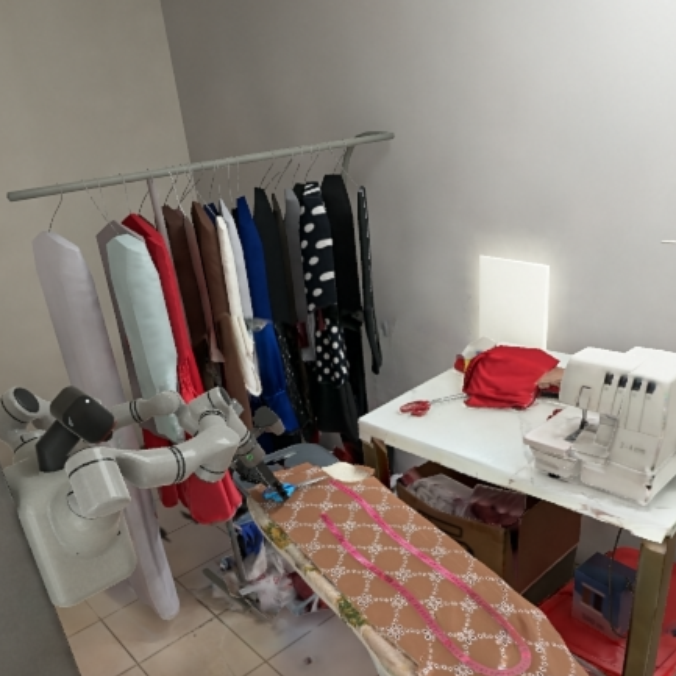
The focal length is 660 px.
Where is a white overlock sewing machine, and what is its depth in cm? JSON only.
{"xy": [628, 455], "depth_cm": 137.9}
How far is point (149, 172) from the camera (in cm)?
192.0
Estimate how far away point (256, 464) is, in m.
1.56
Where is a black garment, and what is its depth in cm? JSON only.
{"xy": [330, 403], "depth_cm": 251.6}
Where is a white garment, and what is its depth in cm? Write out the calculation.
Pixel: (225, 249)
Endpoints: (220, 217), (255, 394)
Apparent size = sqrt((255 - 220)**2 + (394 - 217)**2) = 180 px
Physical size ~ 55.6 cm
Distance = focal length * physical size / apparent size = 660 * 55.6 / 180 = 203.9 cm
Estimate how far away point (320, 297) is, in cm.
234.1
